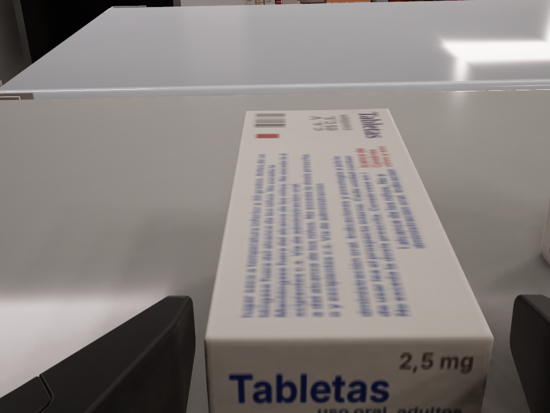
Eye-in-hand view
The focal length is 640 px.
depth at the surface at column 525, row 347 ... 10.1cm.
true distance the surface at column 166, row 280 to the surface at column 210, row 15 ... 47.2cm.
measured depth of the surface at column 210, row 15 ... 62.5cm.
